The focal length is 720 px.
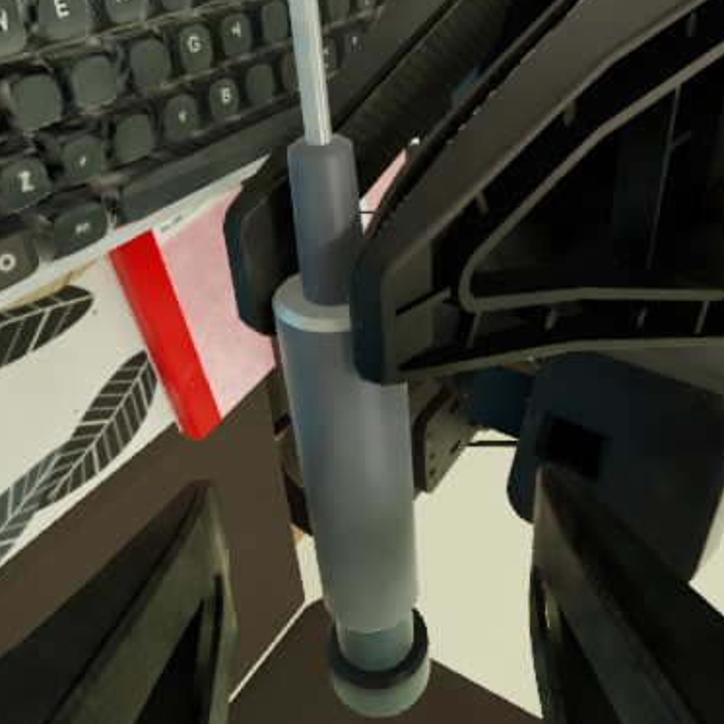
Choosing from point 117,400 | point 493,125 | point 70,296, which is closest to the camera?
point 493,125

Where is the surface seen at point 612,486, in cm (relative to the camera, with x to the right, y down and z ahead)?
(5.1, 2.5, 15.0)

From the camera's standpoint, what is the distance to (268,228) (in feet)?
0.239

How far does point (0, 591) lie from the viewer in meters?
0.614

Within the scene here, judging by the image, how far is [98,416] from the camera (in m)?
0.287

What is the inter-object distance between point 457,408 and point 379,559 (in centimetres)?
45.6

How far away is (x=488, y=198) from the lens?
0.240 ft

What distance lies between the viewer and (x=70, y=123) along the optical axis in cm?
19.6

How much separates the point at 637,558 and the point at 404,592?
34mm

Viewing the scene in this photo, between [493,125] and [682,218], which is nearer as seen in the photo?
[493,125]

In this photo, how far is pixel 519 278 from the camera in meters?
0.086

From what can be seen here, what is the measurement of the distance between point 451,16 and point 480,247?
0.106 feet

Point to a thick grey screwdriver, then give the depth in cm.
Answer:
(383, 670), 10.7 cm

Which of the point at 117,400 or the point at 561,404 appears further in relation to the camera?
the point at 117,400

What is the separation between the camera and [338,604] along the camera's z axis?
0.098m

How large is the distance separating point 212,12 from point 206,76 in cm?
2.0

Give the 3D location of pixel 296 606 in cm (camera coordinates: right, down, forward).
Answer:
(-9.2, 34.1, 104.9)

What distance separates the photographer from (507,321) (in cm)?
9.0
